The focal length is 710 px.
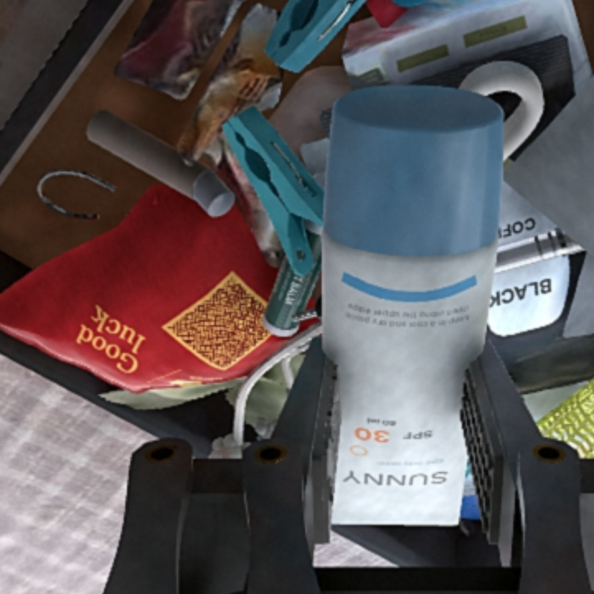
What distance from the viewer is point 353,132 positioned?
139mm

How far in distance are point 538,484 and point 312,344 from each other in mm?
81

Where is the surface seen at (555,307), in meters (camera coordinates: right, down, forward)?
(0.098, 0.004, 0.262)

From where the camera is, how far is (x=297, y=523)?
11.7cm

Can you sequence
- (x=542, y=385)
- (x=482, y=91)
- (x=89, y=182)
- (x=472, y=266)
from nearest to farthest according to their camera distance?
(x=472, y=266)
(x=482, y=91)
(x=542, y=385)
(x=89, y=182)

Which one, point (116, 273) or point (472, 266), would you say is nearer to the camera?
point (472, 266)

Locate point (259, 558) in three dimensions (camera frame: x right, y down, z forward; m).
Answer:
(-0.005, 0.039, 0.110)

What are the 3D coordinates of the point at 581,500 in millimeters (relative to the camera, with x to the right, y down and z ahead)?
(51, 37, 126)

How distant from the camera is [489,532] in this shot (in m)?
0.147

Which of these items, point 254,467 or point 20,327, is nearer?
point 254,467

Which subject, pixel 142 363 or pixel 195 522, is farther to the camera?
pixel 142 363

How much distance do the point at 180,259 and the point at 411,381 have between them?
124 millimetres

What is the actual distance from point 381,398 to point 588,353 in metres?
0.132

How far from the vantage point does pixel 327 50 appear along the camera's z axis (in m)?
0.262

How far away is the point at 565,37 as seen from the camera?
0.666ft

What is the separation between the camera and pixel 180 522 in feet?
0.400

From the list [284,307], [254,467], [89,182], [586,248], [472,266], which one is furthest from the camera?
[89,182]

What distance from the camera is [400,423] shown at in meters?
0.191

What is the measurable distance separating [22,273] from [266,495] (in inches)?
10.90

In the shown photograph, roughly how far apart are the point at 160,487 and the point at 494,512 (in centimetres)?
6.6

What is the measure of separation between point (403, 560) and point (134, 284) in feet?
0.826

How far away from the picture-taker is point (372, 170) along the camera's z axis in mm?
142

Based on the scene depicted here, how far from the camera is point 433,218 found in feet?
0.478
